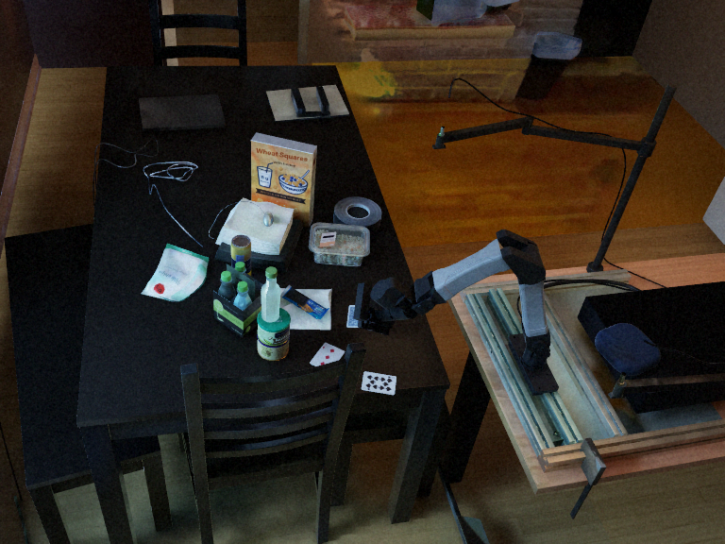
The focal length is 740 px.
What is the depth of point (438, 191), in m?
3.855
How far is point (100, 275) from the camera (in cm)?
214.0
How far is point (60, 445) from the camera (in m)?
2.070
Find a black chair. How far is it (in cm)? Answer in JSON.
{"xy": [275, 455], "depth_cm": 209.9}
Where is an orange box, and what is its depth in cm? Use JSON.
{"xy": [275, 184], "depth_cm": 230.8}
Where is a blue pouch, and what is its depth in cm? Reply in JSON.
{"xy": [622, 355], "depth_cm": 192.5}
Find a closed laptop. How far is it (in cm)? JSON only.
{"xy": [200, 110], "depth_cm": 280.0}
